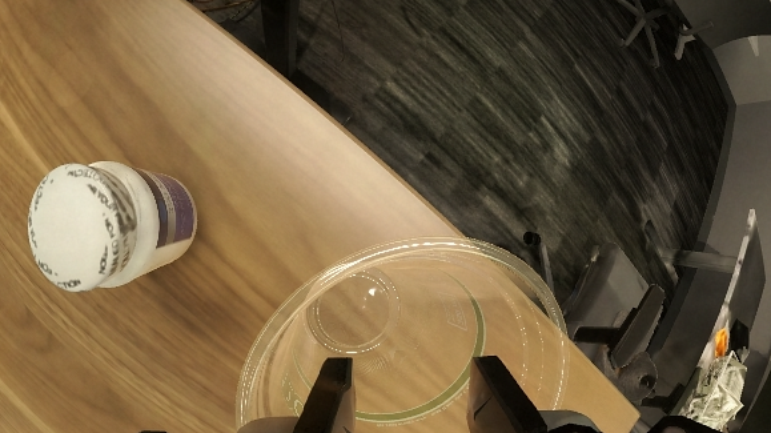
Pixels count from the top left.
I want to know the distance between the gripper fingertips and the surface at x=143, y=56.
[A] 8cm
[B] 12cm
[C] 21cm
C
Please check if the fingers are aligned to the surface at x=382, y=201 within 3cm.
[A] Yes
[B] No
B
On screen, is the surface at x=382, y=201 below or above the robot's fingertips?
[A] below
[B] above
B
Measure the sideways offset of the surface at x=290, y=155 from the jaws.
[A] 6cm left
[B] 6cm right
A
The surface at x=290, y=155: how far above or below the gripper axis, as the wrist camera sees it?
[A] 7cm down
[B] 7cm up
B
